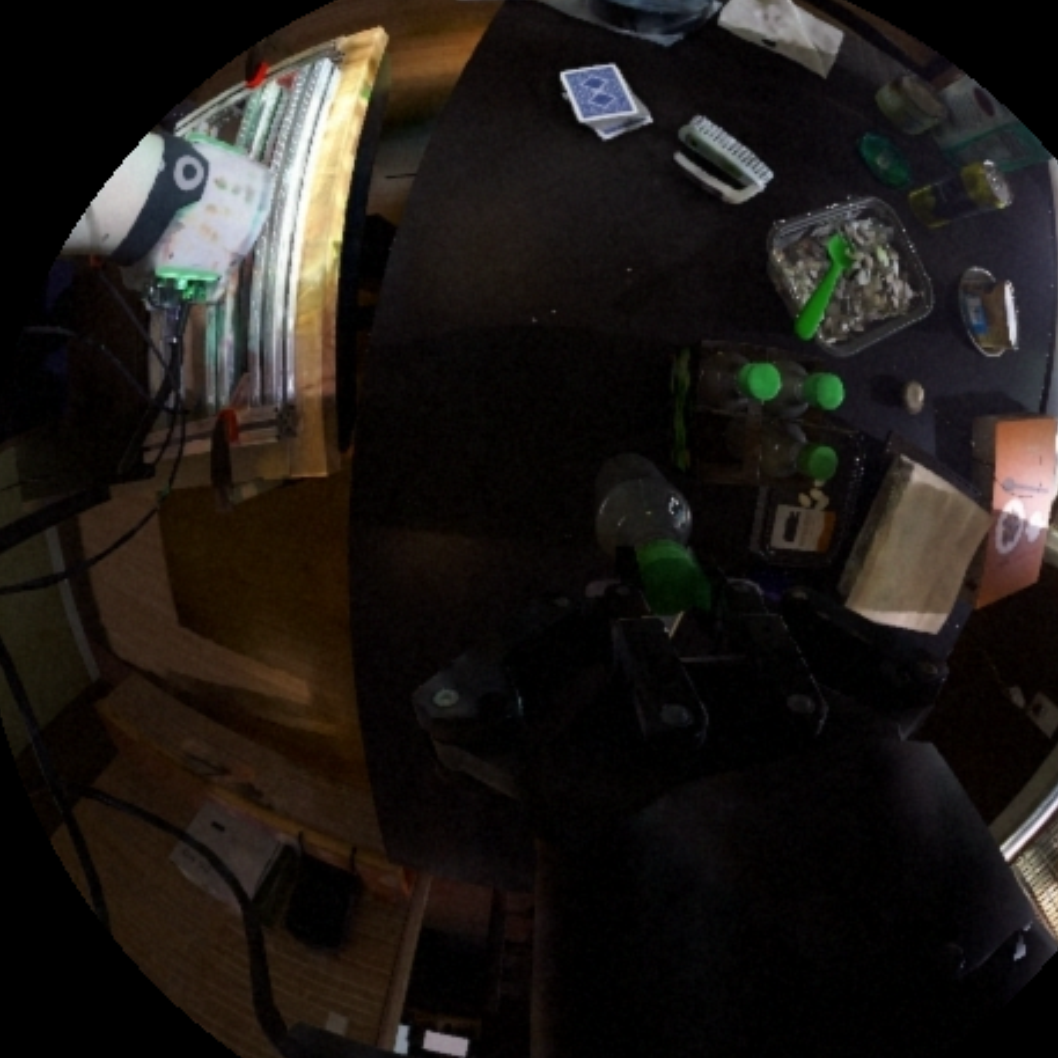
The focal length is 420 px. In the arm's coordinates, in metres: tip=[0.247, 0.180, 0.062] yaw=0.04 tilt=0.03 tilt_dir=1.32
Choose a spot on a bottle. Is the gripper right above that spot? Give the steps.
Bottle: pixel (663, 510)
Going straight down, the gripper lands at: (654, 555)
Error right in the image ≈ 0.007 m
Error up in the image ≈ 0.016 m
Image right, in the arm's axes = (cos(yaw), sin(yaw)) = (cos(0.04), sin(0.04)) = (0.999, 0.040)
Image up, in the arm's axes = (-sin(yaw), cos(yaw)) = (-0.040, 0.999)
Move = error right × image right + error up × image up = 0.007 × (0.999, 0.040) + 0.016 × (-0.040, 0.999) = (0.006, 0.016) m
New position = tip + move = (0.247, 0.180) + (0.006, 0.016) = (0.253, 0.196) m
Length of the move = √(0.006² + 0.016²) = 0.017 m
Lined up (within 0.02 m)? 0.017 < 0.02, so yes
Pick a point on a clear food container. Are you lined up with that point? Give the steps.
Clear food container: pixel (855, 209)
Going straight down, the gripper lands at: (654, 555)
Error right in the image ≈ 0.246 m
Error up in the image ≈ 0.296 m
Image right, in the arm's axes = (cos(yaw), sin(yaw)) = (cos(0.04), sin(0.04)) = (0.999, 0.040)
Image up, in the arm's axes = (-sin(yaw), cos(yaw)) = (-0.040, 0.999)
Move = error right × image right + error up × image up = 0.246 × (0.999, 0.040) + 0.296 × (-0.040, 0.999) = (0.234, 0.306) m
New position = tip + move = (0.247, 0.180) + (0.234, 0.306) = (0.481, 0.486) m
Length of the move = √(0.234² + 0.306²) = 0.385 m
Lined up (within 0.02 m)? 0.385 ≥ 0.02, so no
